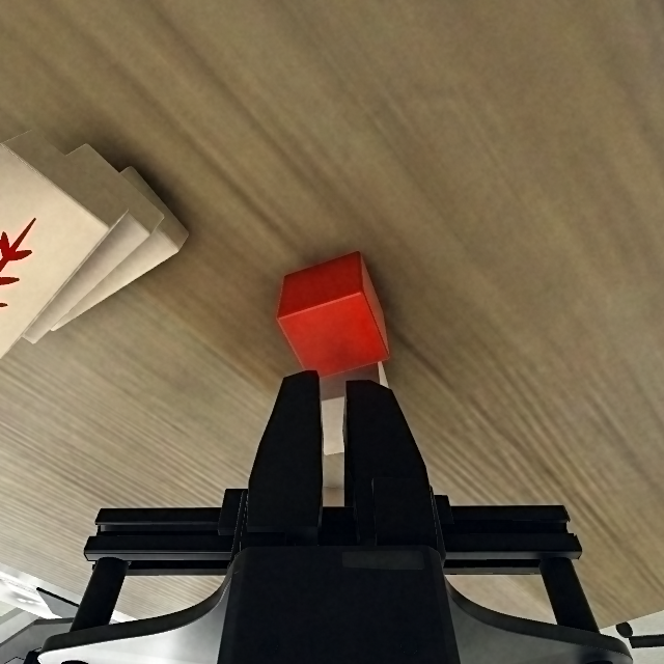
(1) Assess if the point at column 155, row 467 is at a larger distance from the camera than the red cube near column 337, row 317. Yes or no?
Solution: yes
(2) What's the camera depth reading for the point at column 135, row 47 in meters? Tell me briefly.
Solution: It's 0.128 meters away.
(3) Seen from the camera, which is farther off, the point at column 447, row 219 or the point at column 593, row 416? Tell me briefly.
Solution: The more distant is the point at column 593, row 416.
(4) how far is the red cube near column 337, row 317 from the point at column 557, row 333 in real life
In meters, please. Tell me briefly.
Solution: I'd say 0.094 meters.
